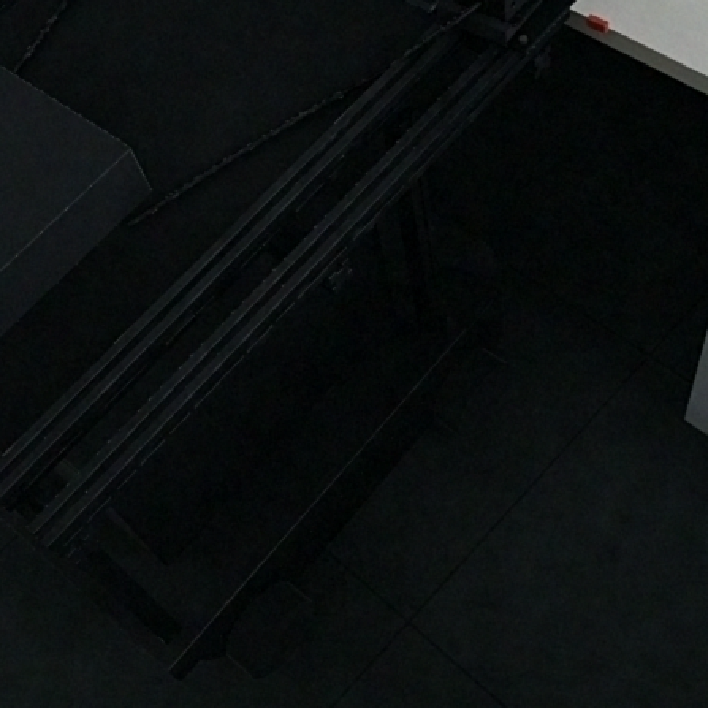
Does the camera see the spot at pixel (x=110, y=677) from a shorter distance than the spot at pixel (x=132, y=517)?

no

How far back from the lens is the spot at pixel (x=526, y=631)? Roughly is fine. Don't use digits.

one hundred fifty-seven centimetres

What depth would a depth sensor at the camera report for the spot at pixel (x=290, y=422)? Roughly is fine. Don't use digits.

one hundred fifty centimetres

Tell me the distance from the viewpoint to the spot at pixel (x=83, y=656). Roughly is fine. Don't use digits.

one hundred sixty-six centimetres

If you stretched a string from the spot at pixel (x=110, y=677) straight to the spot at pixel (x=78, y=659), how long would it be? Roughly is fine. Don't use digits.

six centimetres

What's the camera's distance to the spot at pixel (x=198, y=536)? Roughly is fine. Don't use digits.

one hundred forty-six centimetres

